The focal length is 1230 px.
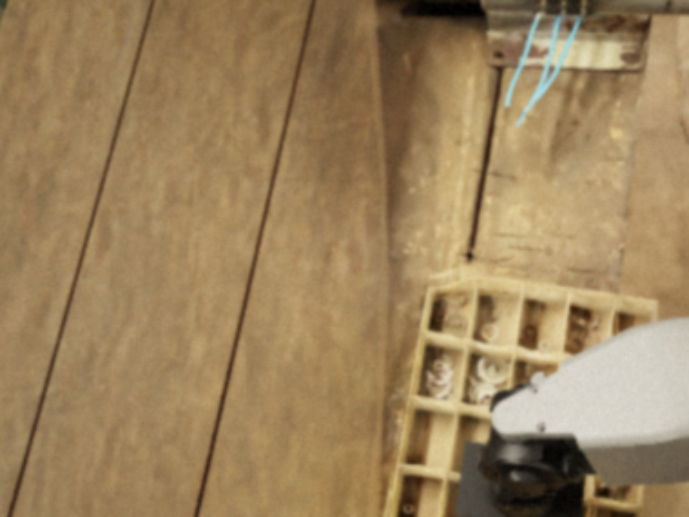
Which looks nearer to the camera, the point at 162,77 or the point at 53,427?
the point at 53,427

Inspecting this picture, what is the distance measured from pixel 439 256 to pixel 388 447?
0.199m

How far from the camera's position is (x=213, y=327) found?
48.26 inches

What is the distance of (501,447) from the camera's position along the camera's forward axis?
87.6cm

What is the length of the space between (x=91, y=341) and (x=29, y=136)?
250 mm

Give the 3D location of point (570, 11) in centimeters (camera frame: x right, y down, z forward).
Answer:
(22.2, -24.3, 121.7)

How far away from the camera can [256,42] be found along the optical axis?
4.407ft

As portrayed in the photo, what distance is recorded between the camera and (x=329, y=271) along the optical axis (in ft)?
4.051

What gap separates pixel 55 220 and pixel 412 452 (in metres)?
0.450

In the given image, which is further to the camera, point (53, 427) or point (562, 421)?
point (53, 427)

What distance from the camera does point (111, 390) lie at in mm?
1213

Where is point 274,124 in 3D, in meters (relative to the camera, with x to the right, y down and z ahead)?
(-0.074, -0.142, 1.304)

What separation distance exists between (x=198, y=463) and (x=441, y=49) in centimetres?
50.3

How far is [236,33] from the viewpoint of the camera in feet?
4.431

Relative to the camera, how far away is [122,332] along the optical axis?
48.59 inches

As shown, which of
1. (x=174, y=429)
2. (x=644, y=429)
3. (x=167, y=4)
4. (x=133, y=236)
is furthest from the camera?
(x=167, y=4)

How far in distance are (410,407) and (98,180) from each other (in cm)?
42.1

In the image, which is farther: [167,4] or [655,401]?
[167,4]

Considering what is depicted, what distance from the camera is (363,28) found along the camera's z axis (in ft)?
4.382

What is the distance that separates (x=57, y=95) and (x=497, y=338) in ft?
1.807

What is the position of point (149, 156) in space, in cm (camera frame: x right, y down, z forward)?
(-20.6, -10.7, 130.5)

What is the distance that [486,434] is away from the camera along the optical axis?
115.3cm

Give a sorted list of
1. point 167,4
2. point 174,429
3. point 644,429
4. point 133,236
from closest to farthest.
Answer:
point 644,429 < point 174,429 < point 133,236 < point 167,4
